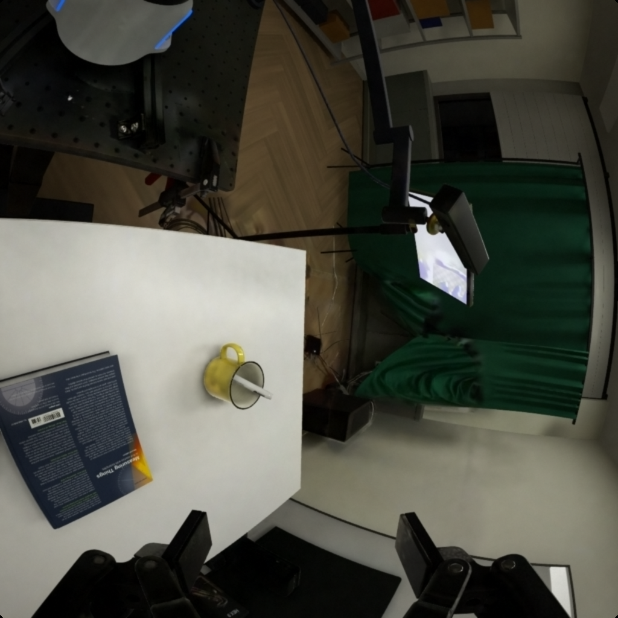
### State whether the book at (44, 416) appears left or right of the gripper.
Left, that's it.

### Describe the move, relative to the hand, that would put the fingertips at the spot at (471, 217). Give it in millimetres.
To get to the spot at (471, 217): 188 mm right, 216 mm up and 167 mm forward.

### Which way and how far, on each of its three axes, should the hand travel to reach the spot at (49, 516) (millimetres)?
Move the gripper 378 mm left, 196 mm down and 134 mm forward.

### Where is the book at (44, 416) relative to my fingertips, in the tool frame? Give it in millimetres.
The TCP reaches the book at (44, 416) after a tool-frame translation of 346 mm left, 32 mm down and 150 mm forward.

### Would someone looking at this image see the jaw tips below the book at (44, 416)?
Yes.

